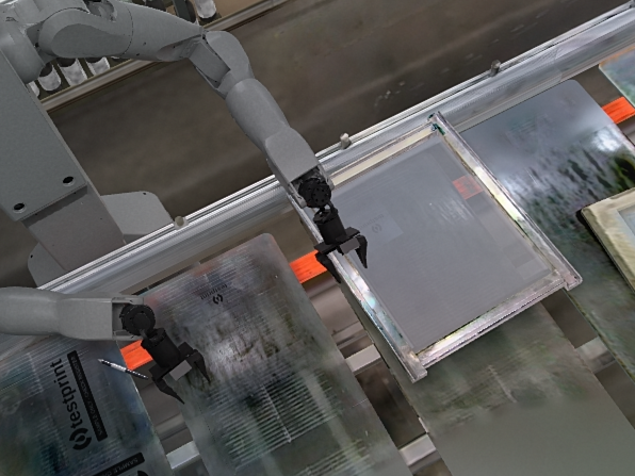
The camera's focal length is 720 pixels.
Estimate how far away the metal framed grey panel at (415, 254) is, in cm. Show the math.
Real size: about 47.4 cm
Edge pixels: (353, 296), (509, 193)
Size in the image = sqrt((509 - 353)^2 + (296 - 193)^2) = 187 px
Distance = focal length * real size / size in the image = 720 * 47.4 / 187 = 182.5 cm
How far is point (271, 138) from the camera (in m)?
1.643
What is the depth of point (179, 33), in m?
1.616
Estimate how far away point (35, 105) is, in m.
1.393
